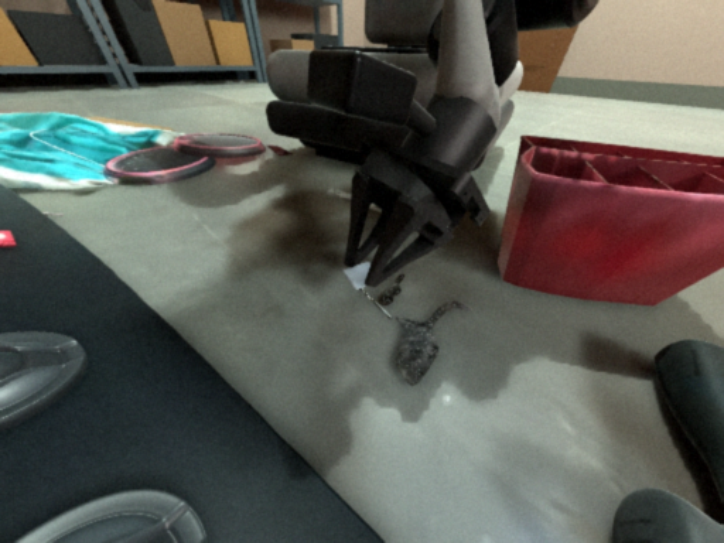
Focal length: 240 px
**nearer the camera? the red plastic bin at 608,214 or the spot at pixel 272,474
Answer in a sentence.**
Of the red plastic bin at 608,214 and the spot at pixel 272,474, the shallower in depth is the spot at pixel 272,474.

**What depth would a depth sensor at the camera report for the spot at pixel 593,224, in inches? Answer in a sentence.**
From the viewpoint of this photo, the spot at pixel 593,224 is 8.2 inches away.

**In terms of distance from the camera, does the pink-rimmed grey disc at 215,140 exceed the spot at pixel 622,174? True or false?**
true

